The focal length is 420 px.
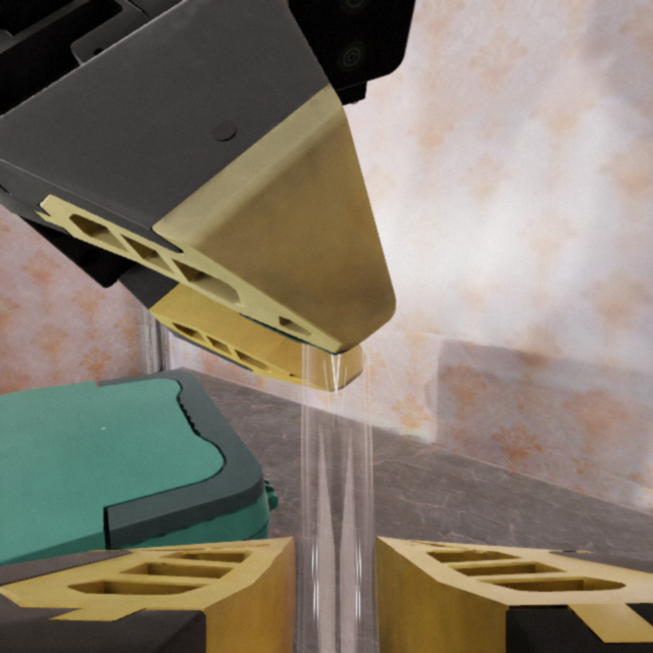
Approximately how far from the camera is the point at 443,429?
566 millimetres

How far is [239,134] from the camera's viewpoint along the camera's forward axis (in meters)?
0.065

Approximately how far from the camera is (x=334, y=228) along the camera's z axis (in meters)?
0.069

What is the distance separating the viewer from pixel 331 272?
0.070 m

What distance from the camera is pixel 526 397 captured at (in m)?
0.496

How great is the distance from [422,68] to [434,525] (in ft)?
1.685

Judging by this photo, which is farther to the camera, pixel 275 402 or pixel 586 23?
pixel 275 402

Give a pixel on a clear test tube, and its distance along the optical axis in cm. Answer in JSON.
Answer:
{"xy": [342, 403], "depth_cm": 8.0}

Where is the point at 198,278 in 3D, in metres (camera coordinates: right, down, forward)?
(-0.025, -0.009, 0.079)

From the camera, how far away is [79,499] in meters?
0.199

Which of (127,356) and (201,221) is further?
(127,356)

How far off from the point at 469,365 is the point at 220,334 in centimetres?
46.2

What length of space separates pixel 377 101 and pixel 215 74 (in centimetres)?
53.8

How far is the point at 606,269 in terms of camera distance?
1.398 feet

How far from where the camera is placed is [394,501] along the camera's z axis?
1.457 ft

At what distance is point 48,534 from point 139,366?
762mm

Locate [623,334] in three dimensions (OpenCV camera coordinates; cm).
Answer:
(30.7, 0.8, 42.9)

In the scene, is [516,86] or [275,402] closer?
[516,86]
